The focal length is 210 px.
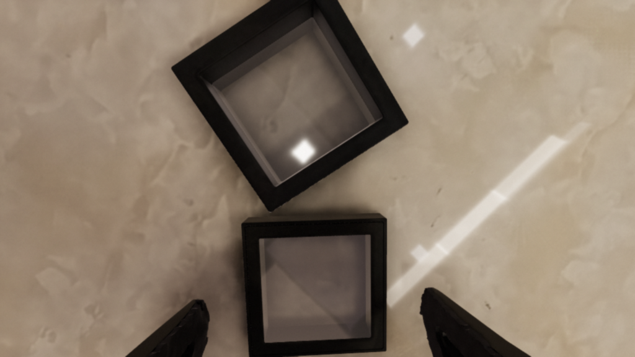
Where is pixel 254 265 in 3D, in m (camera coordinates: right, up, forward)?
(-0.030, -0.042, 0.103)

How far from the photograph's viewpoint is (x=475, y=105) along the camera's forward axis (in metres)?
0.111

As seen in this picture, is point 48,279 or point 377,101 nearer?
point 377,101

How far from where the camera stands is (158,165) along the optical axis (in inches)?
4.27

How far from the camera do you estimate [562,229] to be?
0.119m

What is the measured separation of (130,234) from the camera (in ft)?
0.365

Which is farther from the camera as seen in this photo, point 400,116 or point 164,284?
point 164,284

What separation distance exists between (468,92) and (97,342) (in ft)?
0.779

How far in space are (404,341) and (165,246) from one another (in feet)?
0.463

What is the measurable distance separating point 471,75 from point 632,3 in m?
0.089

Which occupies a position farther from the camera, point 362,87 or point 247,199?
point 247,199

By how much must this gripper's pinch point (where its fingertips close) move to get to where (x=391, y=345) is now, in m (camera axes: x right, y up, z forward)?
(0.043, -0.040, 0.029)

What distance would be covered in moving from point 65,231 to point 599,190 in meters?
0.285

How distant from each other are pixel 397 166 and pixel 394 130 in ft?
0.095

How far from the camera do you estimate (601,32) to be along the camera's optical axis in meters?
0.110

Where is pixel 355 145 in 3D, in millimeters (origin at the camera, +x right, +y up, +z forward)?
(16, 14, 89)

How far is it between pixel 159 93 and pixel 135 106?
0.013 metres

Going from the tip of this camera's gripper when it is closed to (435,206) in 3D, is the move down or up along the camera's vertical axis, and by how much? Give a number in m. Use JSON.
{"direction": "up", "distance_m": 0.040}

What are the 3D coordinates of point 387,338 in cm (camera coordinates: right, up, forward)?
(4.0, -9.0, 12.1)

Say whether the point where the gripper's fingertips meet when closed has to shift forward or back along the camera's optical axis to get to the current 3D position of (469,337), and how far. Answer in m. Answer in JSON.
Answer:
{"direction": "back", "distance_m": 0.027}

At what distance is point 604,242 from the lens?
4.73 inches

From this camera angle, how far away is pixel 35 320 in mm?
114

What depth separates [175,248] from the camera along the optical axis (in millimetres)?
113

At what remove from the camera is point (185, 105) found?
0.106 m

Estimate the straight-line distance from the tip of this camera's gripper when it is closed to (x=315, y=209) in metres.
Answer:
0.043
